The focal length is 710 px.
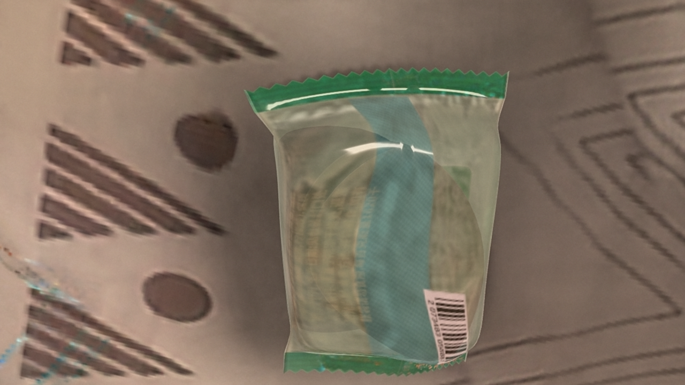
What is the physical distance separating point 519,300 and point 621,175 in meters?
0.04

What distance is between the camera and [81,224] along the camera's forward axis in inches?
6.87

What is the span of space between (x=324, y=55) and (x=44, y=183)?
7.4cm

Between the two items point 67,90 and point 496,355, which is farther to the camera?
point 496,355

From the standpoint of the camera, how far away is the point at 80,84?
0.16 metres

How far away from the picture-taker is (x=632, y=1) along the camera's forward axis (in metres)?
0.16

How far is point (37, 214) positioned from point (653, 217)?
0.15 meters

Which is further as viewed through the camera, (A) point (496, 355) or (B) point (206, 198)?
(A) point (496, 355)

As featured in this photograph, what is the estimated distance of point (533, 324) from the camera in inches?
7.37

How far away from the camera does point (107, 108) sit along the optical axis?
0.16 m

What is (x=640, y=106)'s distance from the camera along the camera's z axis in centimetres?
16.7

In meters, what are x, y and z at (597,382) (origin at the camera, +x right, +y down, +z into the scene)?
(0.070, 0.052, 0.195)

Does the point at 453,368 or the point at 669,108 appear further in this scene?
the point at 453,368

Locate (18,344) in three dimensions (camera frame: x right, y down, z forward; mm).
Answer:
(-86, 41, 190)

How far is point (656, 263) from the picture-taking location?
183 millimetres

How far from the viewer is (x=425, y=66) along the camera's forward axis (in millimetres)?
161

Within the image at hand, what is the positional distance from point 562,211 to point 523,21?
0.05m
